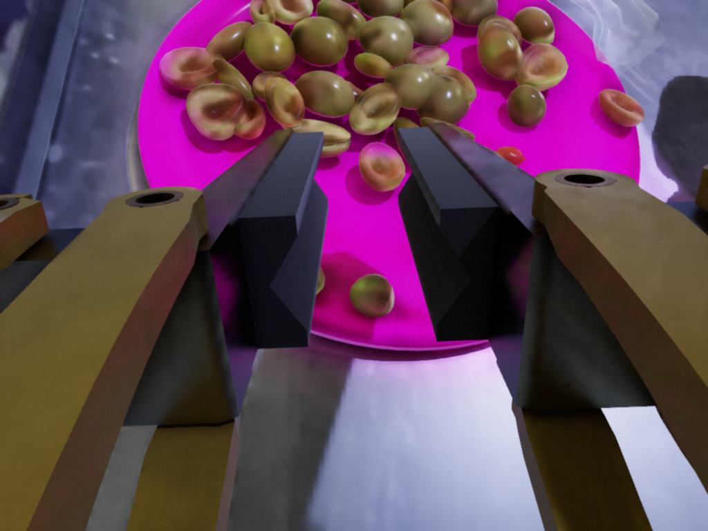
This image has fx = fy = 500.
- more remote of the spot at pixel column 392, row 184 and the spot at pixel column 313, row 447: spot at pixel column 392, row 184
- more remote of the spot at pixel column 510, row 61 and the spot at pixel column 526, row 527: spot at pixel column 510, row 61
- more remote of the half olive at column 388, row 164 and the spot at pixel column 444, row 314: half olive at column 388, row 164
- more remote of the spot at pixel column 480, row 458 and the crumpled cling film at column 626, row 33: crumpled cling film at column 626, row 33
